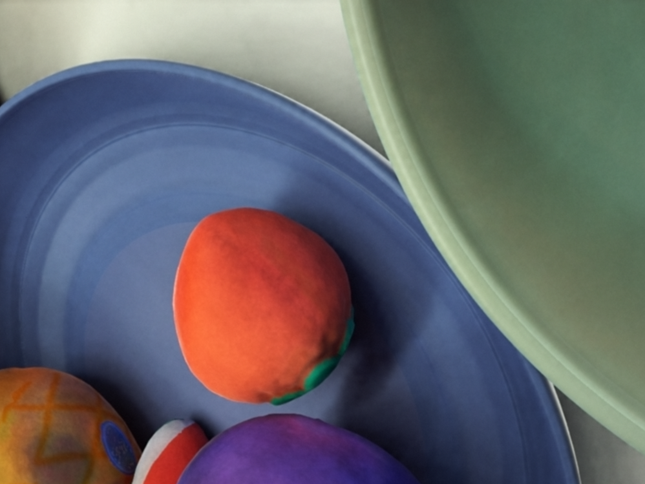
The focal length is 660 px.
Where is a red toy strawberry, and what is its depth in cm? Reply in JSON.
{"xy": [258, 268], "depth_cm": 15.9}
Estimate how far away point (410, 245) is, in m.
0.176
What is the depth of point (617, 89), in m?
0.117
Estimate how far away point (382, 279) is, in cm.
18.9
